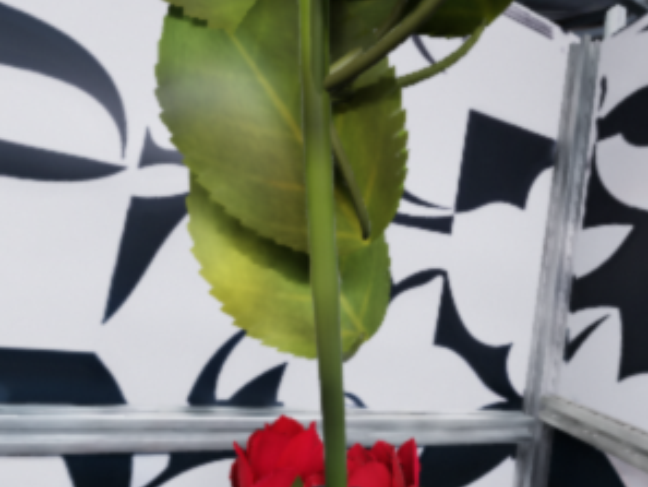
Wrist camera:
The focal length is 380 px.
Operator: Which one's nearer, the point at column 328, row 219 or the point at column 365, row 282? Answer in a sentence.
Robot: The point at column 328, row 219 is the nearer one.
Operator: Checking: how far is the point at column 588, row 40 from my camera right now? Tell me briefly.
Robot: 18.5 inches or so.
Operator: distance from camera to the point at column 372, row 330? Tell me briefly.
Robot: Roughly 3.8 inches from the viewpoint.
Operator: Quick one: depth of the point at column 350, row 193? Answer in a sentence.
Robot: I'd say 2.8 inches.
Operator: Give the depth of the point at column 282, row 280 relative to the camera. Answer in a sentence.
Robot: The point at column 282, row 280 sits about 3.5 inches away.
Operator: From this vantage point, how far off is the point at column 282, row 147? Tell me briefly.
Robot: 2.9 inches.
